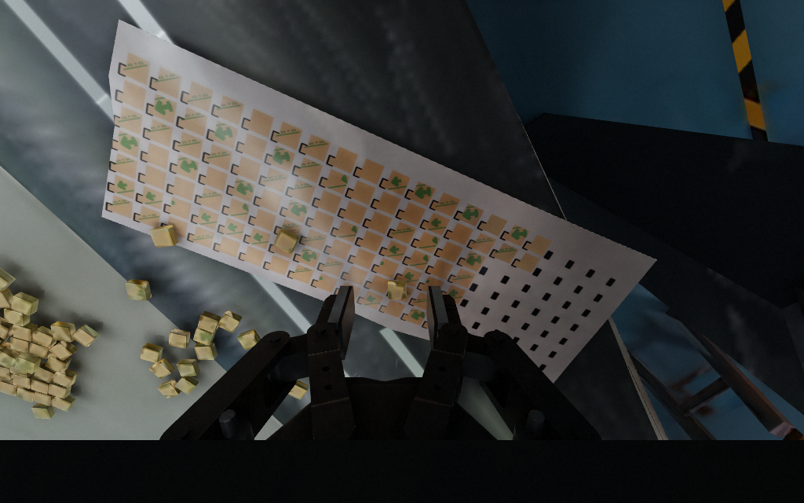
For the next grasp on the surface at <784, 203>, shift left or shift right? Answer: right
Along the approach direction, how far is the surface at <165, 95> past the fingertips (centimetres)? Just the number. Answer: 1.7
Tell me the end-effector-frame translation to the surface at <740, 145>. Give it in centimetres. Just the number. Count right and up and forward as positive. Answer: (35.4, 5.8, 20.7)
Before grasping the surface at <165, 95>, does the gripper need to go left? Answer: Yes
What is the forward (approach-axis) distance from the jaw tips to the surface at <784, 203> (centimetres)? Just the number. Answer: 10.4
